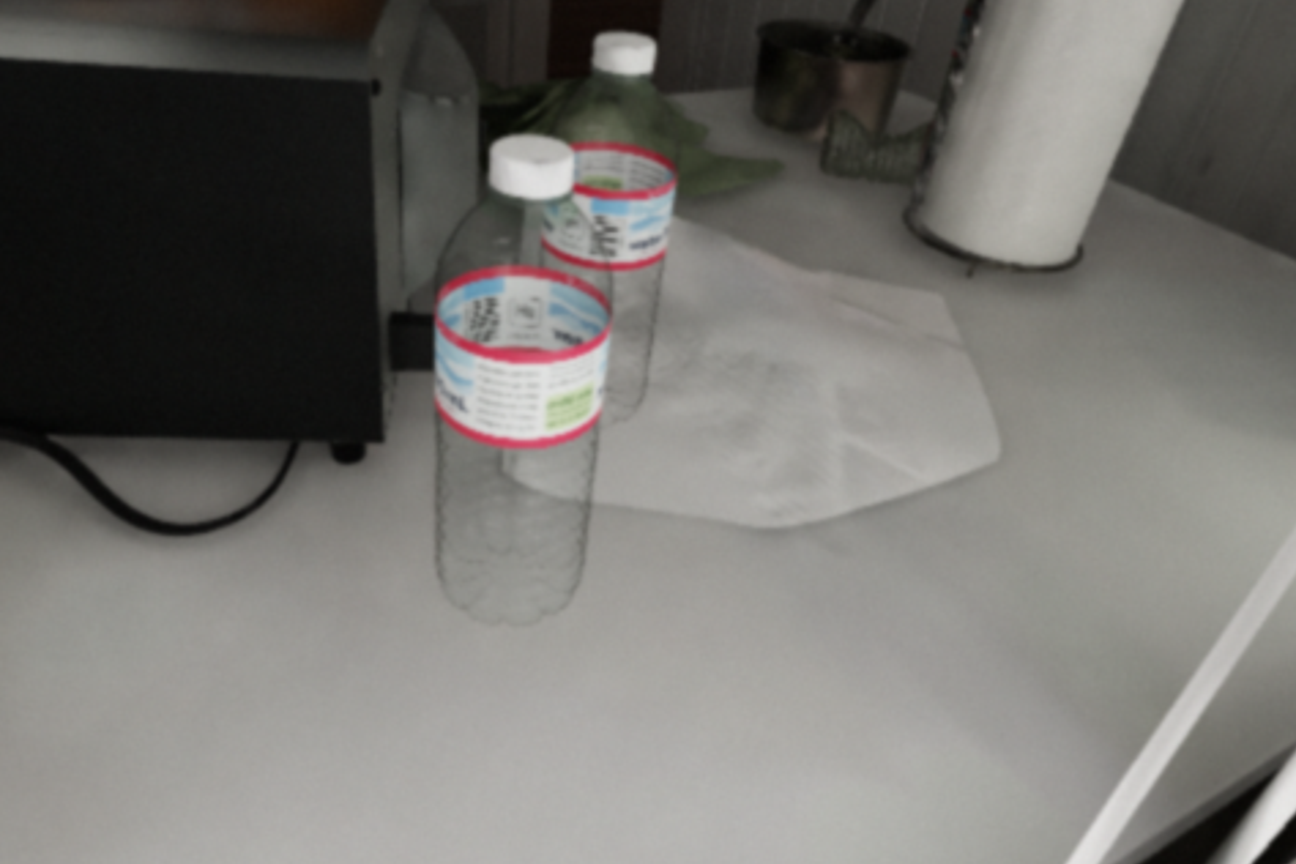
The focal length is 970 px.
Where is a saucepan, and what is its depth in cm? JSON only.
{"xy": [783, 64], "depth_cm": 91.2}
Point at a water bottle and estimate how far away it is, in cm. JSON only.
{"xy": [496, 365], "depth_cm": 32.3}
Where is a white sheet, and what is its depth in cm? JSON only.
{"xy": [761, 425], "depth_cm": 53.0}
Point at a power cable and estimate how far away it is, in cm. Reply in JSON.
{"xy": [170, 529], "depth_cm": 42.3}
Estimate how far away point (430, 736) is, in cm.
35.6
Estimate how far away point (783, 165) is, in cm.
87.0
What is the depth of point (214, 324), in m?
0.413
